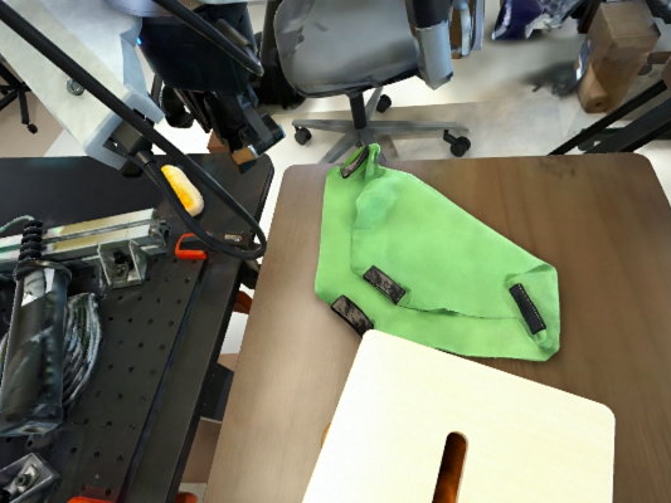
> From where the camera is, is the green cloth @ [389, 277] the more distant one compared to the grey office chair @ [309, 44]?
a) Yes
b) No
b
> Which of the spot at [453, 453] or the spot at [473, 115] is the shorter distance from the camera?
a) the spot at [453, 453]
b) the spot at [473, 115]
a
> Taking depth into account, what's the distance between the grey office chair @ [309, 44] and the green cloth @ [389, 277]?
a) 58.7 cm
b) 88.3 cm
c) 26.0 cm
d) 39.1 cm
b
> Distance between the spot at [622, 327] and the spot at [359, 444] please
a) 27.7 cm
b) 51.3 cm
a
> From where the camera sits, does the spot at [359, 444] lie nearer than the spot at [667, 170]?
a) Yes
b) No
a
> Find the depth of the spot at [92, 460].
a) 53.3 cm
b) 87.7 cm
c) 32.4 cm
c
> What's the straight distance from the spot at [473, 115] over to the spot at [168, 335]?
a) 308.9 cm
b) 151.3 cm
b
